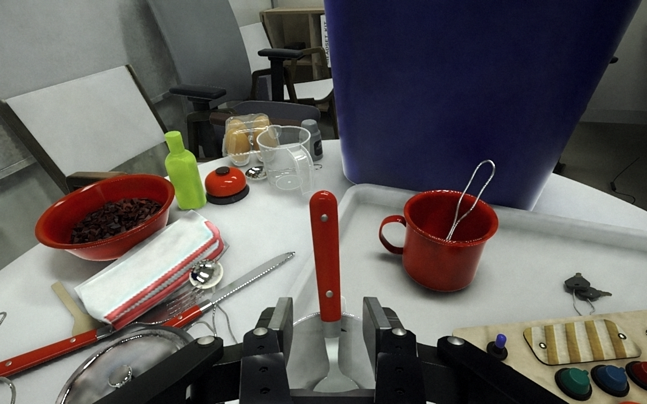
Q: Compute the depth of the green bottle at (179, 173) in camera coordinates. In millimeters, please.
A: 470 millimeters
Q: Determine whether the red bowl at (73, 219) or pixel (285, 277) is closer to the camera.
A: pixel (285, 277)
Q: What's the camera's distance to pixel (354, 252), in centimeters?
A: 40.6 centimeters
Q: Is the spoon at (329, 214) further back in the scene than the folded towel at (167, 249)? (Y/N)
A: N
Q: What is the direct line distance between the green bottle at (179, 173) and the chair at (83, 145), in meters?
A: 0.859 meters
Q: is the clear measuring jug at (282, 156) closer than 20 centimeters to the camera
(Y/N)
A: N
